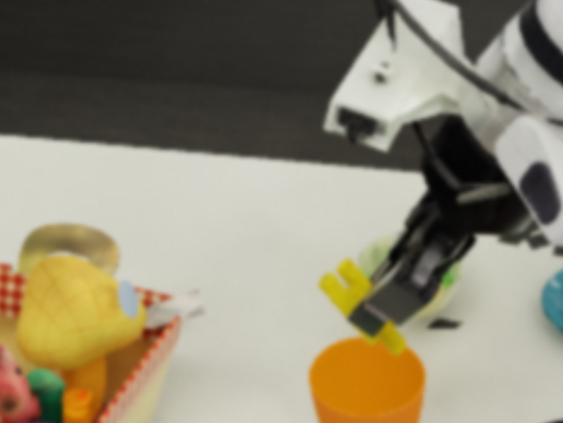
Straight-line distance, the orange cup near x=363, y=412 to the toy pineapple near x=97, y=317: 20.8cm.
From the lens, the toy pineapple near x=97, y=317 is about 93.7cm away.
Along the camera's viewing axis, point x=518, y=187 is 76.7cm out.
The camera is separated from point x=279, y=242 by 121.5cm.
